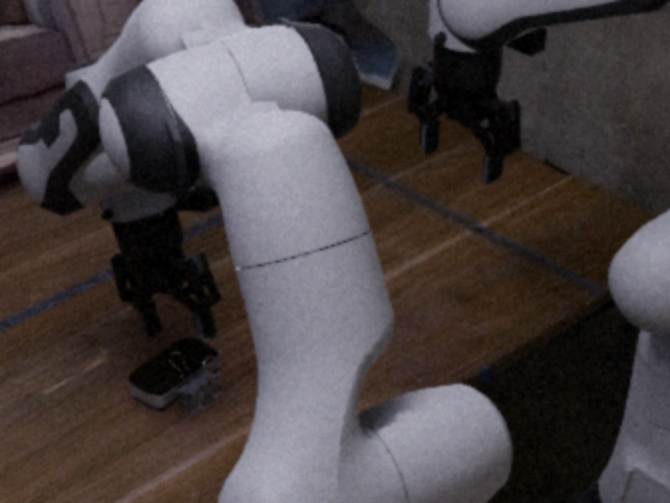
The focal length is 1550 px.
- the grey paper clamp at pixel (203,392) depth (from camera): 1.82 meters
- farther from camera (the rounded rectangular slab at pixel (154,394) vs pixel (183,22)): The rounded rectangular slab at pixel (154,394)
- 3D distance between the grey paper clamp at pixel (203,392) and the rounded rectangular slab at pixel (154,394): 0.06 meters
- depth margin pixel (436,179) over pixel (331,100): 1.04 meters
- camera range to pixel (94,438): 1.78 meters
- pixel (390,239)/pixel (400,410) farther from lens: Pixel (390,239)
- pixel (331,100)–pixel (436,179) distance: 1.05 meters
